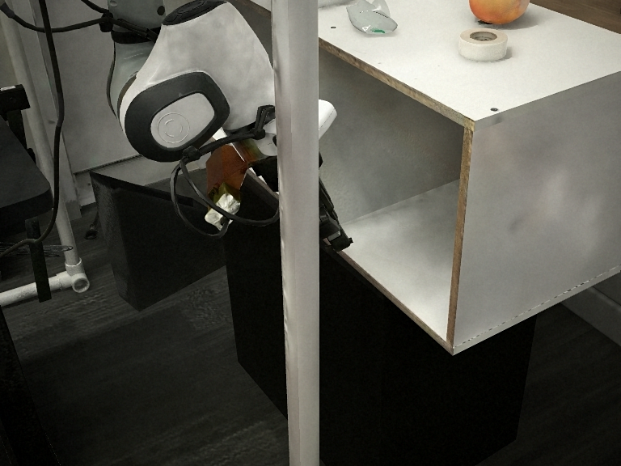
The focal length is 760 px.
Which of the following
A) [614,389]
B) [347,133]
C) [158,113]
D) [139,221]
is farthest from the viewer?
[139,221]

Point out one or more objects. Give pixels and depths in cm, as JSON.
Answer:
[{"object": "clear plastic bag", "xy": [371, 13], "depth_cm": 95.2}]

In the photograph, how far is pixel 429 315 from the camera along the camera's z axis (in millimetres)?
965

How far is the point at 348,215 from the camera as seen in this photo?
3.745 ft

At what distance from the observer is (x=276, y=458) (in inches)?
57.62

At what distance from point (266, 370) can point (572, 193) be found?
829 millimetres

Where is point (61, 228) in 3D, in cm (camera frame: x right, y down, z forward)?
(-60.0, -1.1, 184.4)

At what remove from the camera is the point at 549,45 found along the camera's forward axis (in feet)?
2.936

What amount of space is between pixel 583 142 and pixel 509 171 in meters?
0.112

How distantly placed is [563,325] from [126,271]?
101.1 cm

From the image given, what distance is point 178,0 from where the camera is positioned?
147.7cm

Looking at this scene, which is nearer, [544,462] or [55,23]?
[544,462]

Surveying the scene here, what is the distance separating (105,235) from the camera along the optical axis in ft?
5.784

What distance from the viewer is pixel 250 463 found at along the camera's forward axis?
145.6cm

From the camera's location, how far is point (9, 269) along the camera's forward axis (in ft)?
6.558

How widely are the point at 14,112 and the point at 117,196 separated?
0.746m

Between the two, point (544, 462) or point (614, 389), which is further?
point (614, 389)

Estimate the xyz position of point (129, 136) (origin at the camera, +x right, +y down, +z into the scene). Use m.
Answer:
(-0.189, -0.101, 0.799)
